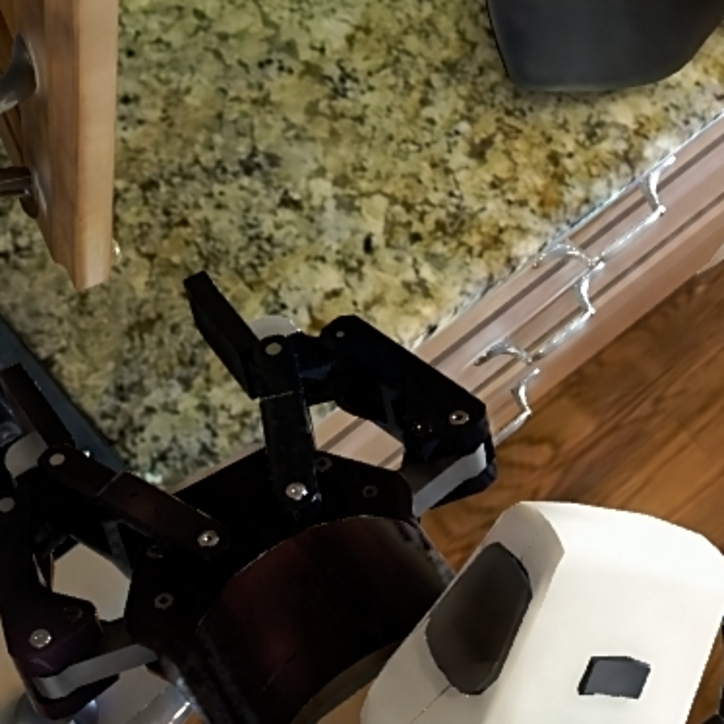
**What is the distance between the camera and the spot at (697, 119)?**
1.48 m

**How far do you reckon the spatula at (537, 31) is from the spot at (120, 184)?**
0.27 m

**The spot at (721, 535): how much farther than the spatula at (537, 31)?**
0.90 m

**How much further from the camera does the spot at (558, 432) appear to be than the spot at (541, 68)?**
0.92 m

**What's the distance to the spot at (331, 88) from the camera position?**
1.46 m

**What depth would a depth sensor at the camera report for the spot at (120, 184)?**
1.42 m

